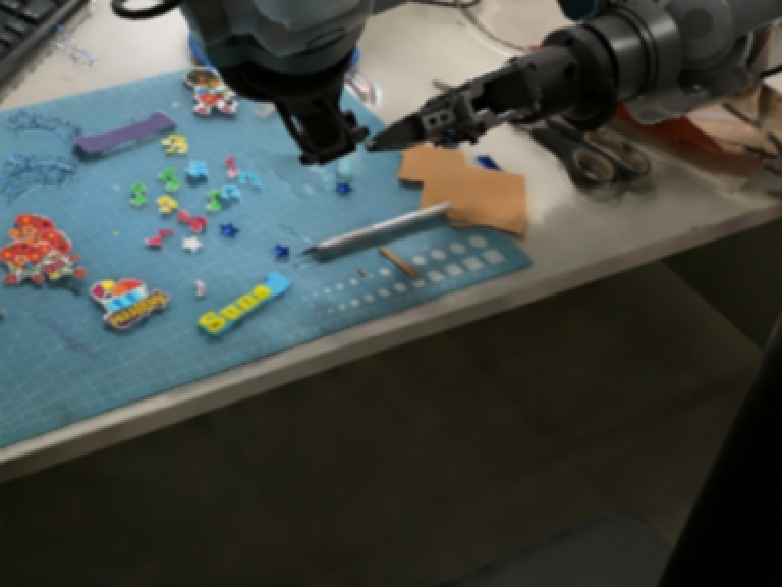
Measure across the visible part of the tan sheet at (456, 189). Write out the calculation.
Real size ≈ 9.9 cm
Edge pixels: (397, 176), (527, 205)
Apparent size = sqrt((527 - 397)^2 + (205 - 176)^2) = 133 px
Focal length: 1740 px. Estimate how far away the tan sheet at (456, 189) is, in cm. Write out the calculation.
Depth = focal length * real size / apparent size = 1740 * 9.9 / 133 = 129.5 cm
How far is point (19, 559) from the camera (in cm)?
188.2
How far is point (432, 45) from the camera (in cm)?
145.9
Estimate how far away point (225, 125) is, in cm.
130.8
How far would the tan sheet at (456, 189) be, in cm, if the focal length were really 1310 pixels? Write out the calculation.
Depth = focal length * real size / apparent size = 1310 * 9.9 / 133 = 97.5 cm
